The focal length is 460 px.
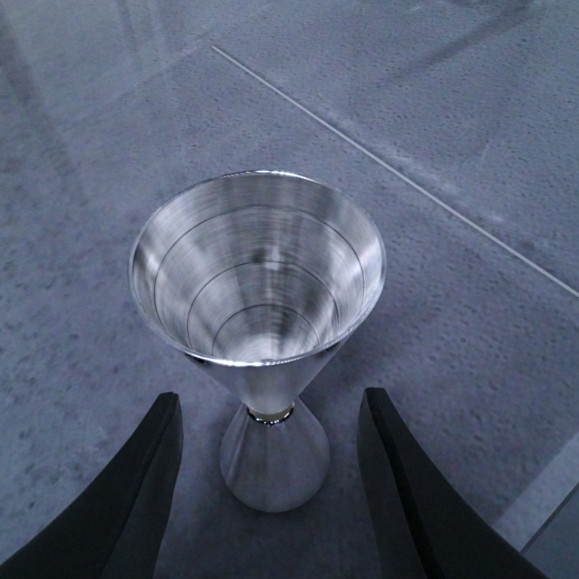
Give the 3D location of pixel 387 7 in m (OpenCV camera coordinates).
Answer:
(0.087, -0.252, 0.414)

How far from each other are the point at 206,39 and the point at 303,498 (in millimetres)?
359

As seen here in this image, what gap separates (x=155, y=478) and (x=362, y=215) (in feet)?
0.261

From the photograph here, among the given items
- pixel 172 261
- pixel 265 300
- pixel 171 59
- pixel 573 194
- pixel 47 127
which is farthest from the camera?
pixel 171 59

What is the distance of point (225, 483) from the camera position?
0.169 meters

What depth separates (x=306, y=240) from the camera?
10.6 centimetres

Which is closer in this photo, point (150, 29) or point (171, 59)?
point (171, 59)

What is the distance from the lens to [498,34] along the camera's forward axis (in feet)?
1.256

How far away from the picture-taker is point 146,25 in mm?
395

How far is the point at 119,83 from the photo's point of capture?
338mm

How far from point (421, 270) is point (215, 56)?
249 mm

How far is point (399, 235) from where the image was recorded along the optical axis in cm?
24.5

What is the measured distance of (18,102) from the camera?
1.060 feet

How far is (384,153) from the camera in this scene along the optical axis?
0.287m

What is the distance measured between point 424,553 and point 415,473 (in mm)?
22

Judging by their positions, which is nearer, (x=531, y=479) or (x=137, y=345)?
(x=531, y=479)

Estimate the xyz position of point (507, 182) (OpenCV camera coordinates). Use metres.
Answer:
(0.127, -0.062, 0.270)
